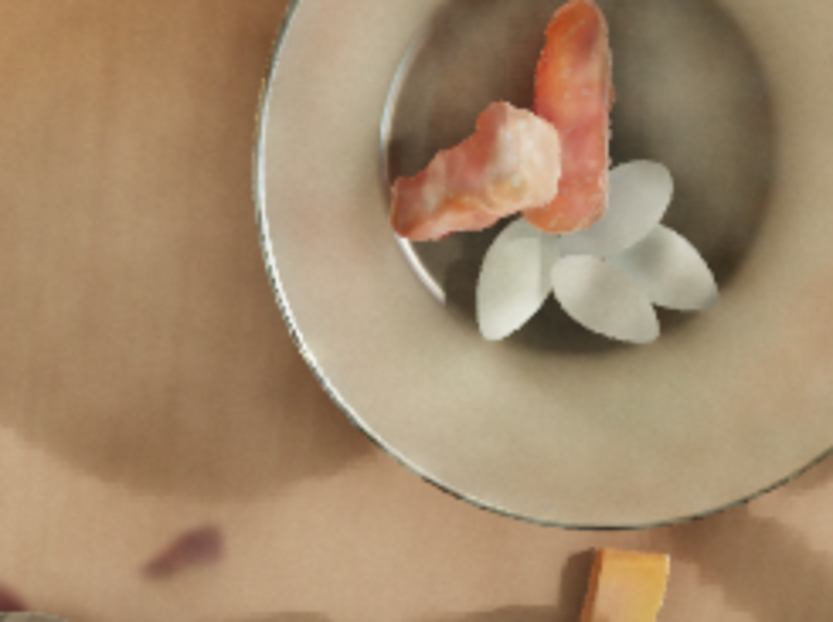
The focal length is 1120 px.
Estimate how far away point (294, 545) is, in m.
0.183
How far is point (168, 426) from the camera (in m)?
0.175
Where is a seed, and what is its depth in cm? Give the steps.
Position in the image: (640, 205)
Edge pixels: (590, 254), (659, 163)
Apparent span = √((659 − 590)² + (254 − 163)²) = 114 px
True span ≈ 1.6 cm
Distance from the camera = focal length × true span ÷ apparent span = 1120 × 1.6 ÷ 114 = 15.7 cm
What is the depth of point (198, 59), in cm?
15.9
